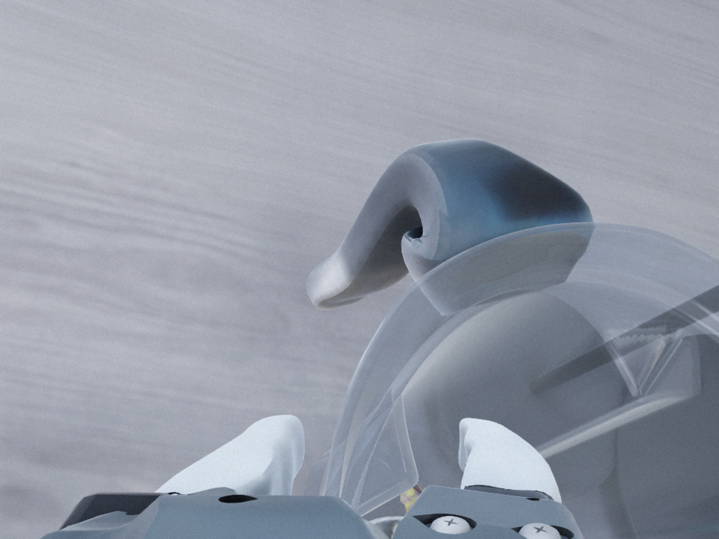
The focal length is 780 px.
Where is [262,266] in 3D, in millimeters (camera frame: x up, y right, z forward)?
(2, -50, 398)

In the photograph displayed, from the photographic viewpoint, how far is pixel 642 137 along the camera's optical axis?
21.18 inches

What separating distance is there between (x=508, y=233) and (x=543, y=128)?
0.321 m

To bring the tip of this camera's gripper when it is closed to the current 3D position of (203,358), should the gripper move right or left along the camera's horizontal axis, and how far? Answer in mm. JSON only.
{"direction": "left", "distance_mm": 73}

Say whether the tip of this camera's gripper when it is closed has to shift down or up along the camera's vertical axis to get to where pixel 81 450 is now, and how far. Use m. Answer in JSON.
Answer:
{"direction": "down", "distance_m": 0.043}

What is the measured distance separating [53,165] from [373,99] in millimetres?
189

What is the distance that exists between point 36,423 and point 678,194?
0.423 meters

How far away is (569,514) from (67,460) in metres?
0.284

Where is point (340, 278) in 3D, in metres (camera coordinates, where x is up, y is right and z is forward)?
(-0.003, -0.007, 0.289)

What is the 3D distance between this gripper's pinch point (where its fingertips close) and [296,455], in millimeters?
16

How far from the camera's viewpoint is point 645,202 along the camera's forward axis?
1.685ft

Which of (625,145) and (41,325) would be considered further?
(625,145)

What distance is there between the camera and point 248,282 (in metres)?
0.392

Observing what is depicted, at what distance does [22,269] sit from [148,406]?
0.086 m

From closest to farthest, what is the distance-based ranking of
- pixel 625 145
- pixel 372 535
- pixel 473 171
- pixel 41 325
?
pixel 372 535
pixel 473 171
pixel 41 325
pixel 625 145

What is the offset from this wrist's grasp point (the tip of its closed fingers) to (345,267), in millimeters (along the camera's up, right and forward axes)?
(36, -4, 116)

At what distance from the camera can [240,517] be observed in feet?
0.282

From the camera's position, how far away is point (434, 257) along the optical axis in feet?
0.667

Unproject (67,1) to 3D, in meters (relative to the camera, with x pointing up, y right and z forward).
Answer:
(0.145, -0.158, 0.421)

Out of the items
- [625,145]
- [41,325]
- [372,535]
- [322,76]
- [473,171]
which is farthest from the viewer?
[625,145]

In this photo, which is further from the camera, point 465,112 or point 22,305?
point 465,112

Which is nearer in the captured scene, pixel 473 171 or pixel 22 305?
pixel 473 171

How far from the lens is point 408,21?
50.4cm

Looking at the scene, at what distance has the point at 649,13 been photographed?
1.961 ft

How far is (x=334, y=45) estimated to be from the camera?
18.67 inches

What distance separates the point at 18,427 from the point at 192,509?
0.274 meters

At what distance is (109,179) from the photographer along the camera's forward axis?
15.28 inches
